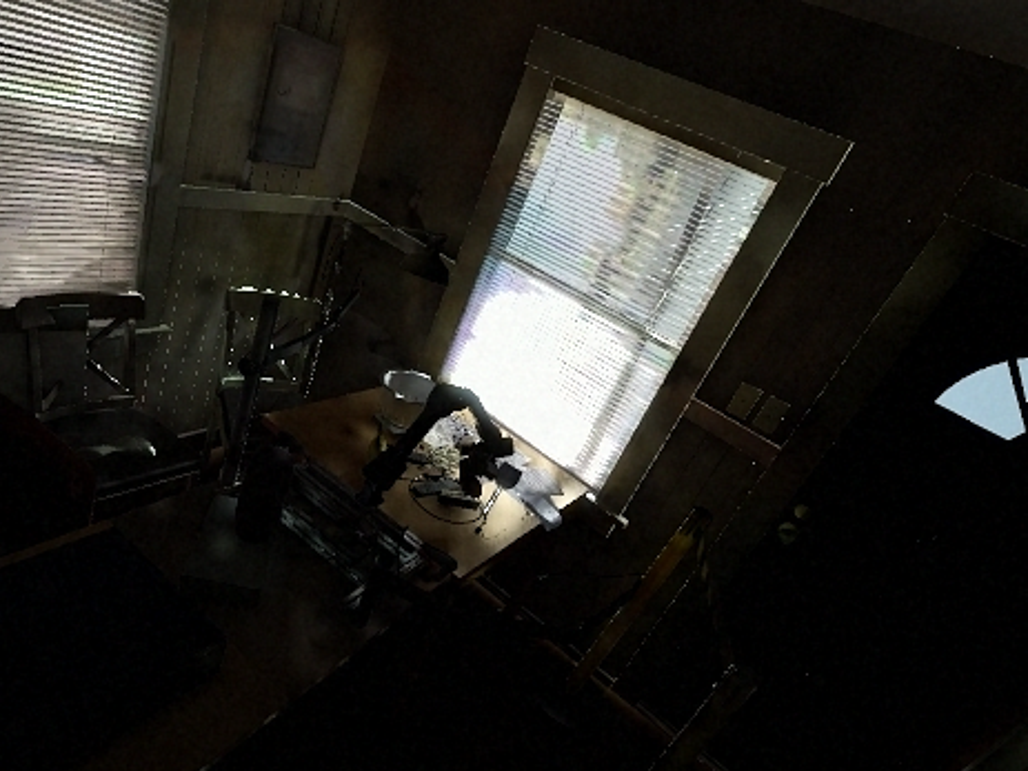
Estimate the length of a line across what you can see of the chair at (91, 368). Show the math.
Real size: about 71.1 cm
Edge pixels: (63, 293), (141, 498)
Size in pixels = sqrt((141 - 63)^2 + (498 - 293)^2) = 219 px
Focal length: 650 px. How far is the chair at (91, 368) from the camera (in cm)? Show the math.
Depth = focal length * real size / size in pixels = 650 * 71.1 / 219 = 211.0 cm
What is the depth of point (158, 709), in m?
1.17
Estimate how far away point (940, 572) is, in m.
2.01
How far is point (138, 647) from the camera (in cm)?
113.6
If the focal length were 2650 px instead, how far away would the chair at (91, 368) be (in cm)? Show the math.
Depth = focal length * real size / size in pixels = 2650 * 71.1 / 219 = 860.3 cm
